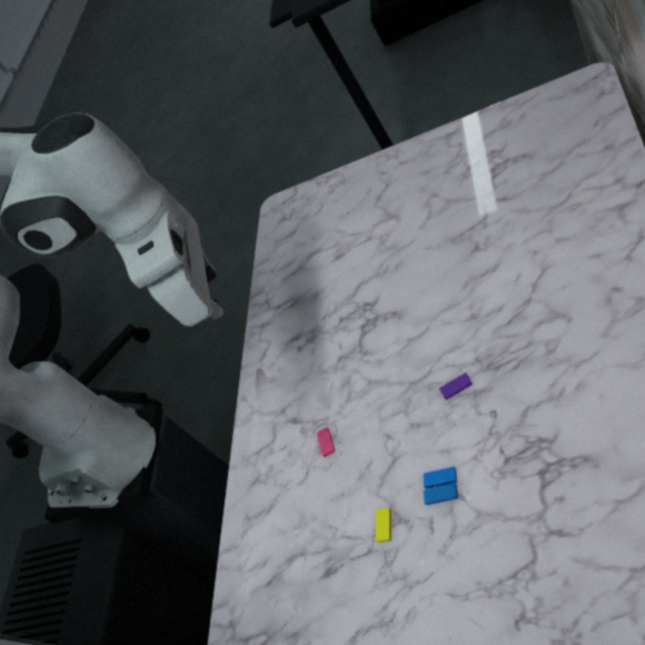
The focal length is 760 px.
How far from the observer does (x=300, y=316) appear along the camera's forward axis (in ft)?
4.268

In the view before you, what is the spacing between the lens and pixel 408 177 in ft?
4.526

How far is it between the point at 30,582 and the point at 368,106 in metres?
1.446

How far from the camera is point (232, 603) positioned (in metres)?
1.027

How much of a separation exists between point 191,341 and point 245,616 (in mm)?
1707

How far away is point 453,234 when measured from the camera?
1.238 meters

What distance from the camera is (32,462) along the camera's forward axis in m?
2.685

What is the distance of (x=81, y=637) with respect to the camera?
4.065 feet

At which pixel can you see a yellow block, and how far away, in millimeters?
(385, 526), 975 millimeters

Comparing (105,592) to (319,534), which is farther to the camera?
(105,592)

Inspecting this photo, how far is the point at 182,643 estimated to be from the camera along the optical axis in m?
1.392

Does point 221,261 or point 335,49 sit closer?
point 335,49

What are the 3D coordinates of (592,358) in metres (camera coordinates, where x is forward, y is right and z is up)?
(0.980, 0.345, -0.046)

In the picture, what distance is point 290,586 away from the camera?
99.8 cm

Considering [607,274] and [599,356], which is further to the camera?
[607,274]

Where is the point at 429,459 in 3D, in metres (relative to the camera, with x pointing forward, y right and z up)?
(1.009, 0.142, -0.181)

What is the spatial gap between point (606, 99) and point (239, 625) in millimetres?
983

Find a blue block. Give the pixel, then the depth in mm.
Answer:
(432, 498), 965 mm

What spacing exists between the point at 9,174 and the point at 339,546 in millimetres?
633
